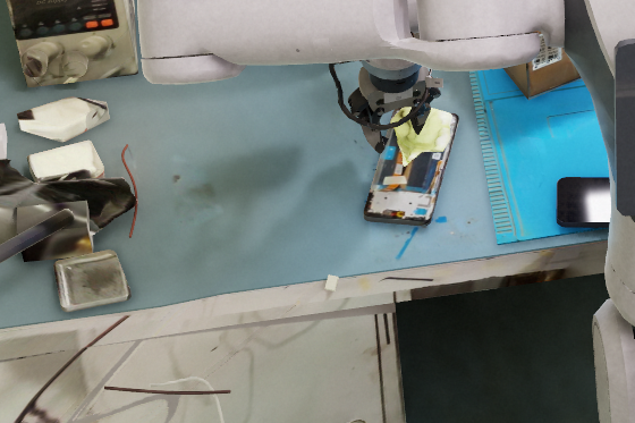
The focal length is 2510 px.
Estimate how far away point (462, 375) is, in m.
3.630
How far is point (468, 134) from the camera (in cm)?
293.1
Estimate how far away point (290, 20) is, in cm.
235.7
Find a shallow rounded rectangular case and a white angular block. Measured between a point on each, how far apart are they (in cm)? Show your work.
Shallow rounded rectangular case: at (75, 279), depth: about 282.8 cm
White angular block: at (77, 117), depth: about 296.8 cm
Offset across the image: about 18.5 cm
Depth offset = 296.8 - 282.8 = 14.0 cm
Distance = sqrt(offset across the image^2 + depth offset^2) = sqrt(18.5^2 + 14.0^2) = 23.2 cm
